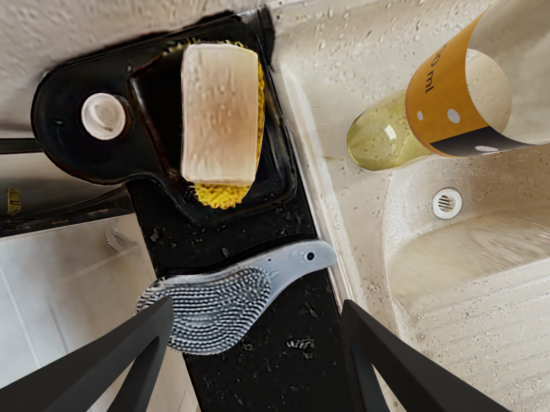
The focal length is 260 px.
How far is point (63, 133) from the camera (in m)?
0.217
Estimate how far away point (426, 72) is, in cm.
12.6
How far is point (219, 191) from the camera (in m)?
0.194
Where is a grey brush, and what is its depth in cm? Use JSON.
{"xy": [246, 285], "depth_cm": 21.6}
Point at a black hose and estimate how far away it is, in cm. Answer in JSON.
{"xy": [15, 147], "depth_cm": 26.5}
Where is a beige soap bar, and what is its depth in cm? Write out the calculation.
Position in the image: (206, 151)
Opposite edges: (218, 184), (220, 42)
Span in the image = sqrt((220 - 218)^2 + (184 - 42)^2) = 142 px
Real span: about 8.6 cm
Distance = focal length * real span / span in the image = 260 * 8.6 / 142 = 15.7 cm
